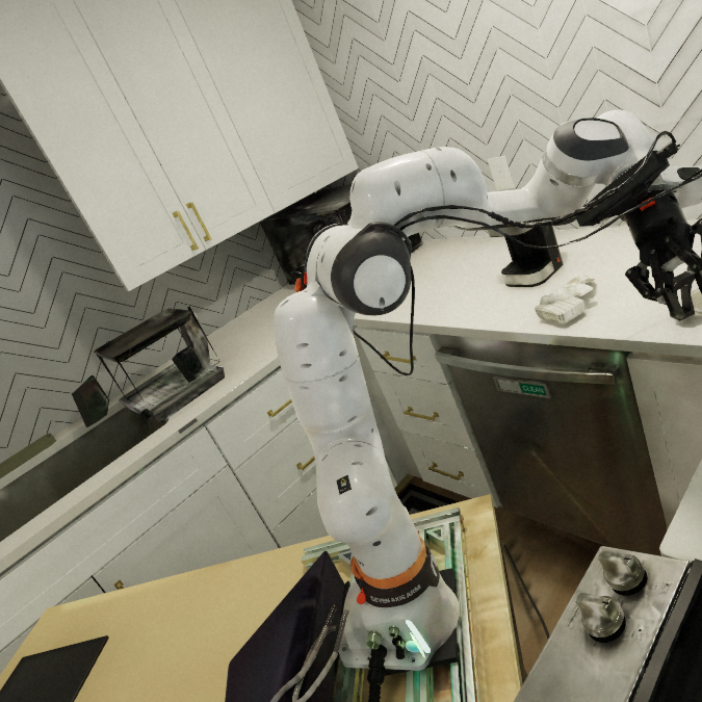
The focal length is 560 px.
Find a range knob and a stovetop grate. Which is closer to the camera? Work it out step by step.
Range knob: at (611, 614), depth ~ 69.0 cm
Stovetop grate: at (643, 692), depth ~ 60.2 cm
Comparison: 60.2 < 69.0
Closer: stovetop grate
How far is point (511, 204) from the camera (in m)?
0.903
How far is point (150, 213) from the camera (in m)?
1.907
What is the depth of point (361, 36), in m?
2.110
